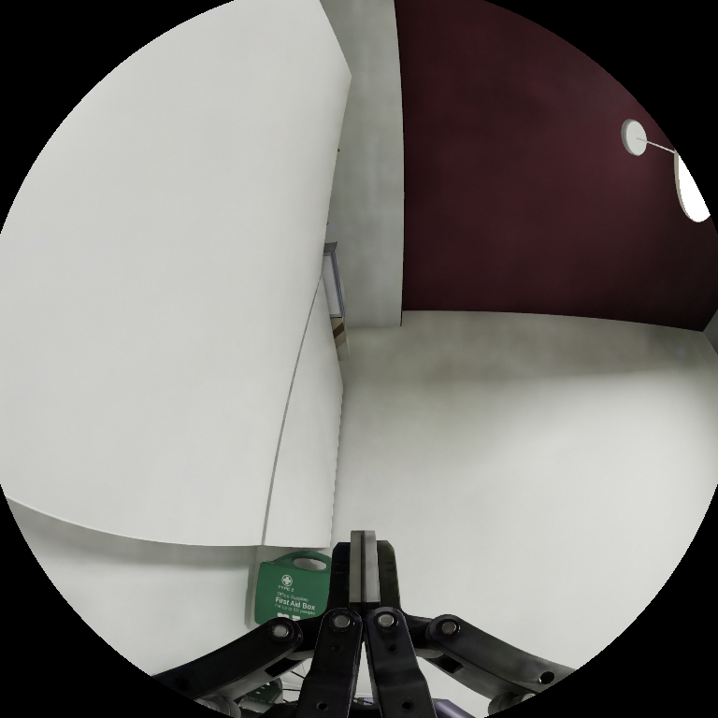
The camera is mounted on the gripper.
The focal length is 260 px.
Measured from the camera, the closer of the grey box seen at (x=339, y=308) and the cardboard box seen at (x=343, y=356) is the grey box.
Comparing the cabinet door seen at (x=287, y=505) and point (x=313, y=368), the more distant object is point (x=313, y=368).
The depth of point (x=476, y=209) is 106.5cm.
